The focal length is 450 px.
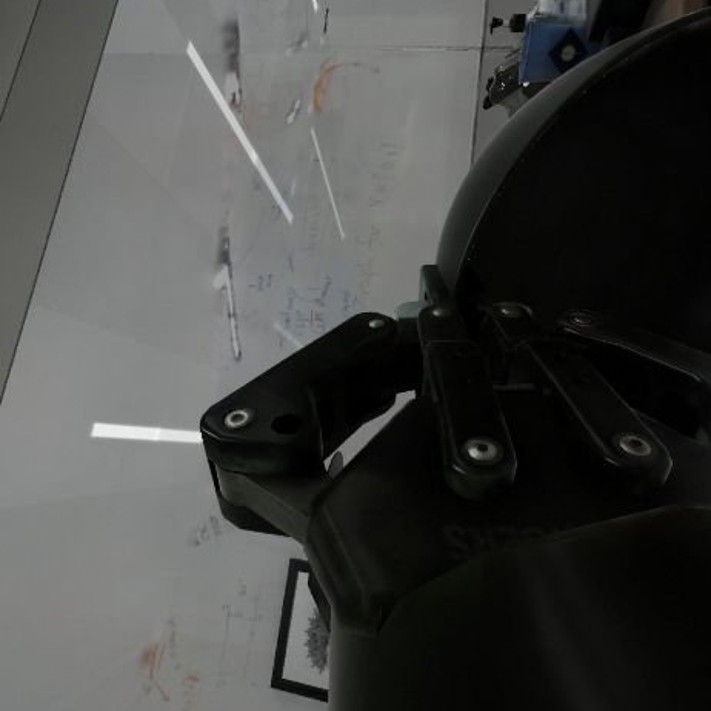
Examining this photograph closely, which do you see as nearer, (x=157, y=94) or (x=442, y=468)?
(x=442, y=468)

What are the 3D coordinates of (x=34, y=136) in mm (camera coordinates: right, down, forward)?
(-1015, -697, 1437)

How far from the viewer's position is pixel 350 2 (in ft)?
4.450

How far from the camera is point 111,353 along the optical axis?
4.078ft

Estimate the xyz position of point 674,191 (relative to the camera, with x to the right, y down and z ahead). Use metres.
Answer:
(0.152, -0.078, 0.206)

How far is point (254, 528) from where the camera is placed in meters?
0.095

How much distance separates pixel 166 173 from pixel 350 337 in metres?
1.444

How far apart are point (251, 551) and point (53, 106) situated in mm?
1502

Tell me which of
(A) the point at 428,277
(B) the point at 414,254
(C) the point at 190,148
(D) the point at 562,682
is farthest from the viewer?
(C) the point at 190,148

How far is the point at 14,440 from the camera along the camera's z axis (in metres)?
1.235

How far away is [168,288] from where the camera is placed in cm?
125.6

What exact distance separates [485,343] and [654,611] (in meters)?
0.099

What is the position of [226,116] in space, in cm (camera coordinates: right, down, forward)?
(-38.4, -72.0, 134.1)

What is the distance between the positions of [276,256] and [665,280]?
1.092 m

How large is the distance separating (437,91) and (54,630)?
1.713 metres

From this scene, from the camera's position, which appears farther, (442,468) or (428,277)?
(428,277)

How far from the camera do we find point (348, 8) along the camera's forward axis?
4.438ft

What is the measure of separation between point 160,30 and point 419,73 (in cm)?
86.7

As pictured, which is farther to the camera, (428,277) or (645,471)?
(428,277)

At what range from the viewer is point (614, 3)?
1.901ft

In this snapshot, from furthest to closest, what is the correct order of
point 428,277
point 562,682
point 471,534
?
point 428,277 → point 471,534 → point 562,682

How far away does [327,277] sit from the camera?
1.189 meters

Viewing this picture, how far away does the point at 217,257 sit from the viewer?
1251 mm
